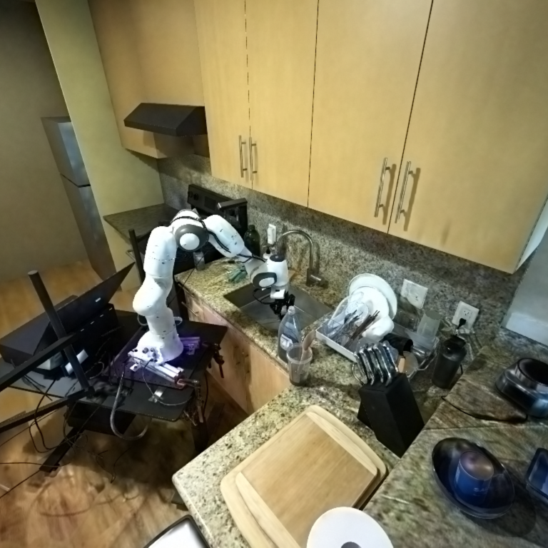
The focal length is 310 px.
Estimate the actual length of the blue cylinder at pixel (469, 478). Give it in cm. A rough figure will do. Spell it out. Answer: Thirteen centimetres.
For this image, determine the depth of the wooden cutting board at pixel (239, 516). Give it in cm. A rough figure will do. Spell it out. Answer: Eighty-four centimetres.
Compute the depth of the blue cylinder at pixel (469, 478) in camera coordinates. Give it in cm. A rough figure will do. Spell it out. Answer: Seventy-five centimetres.
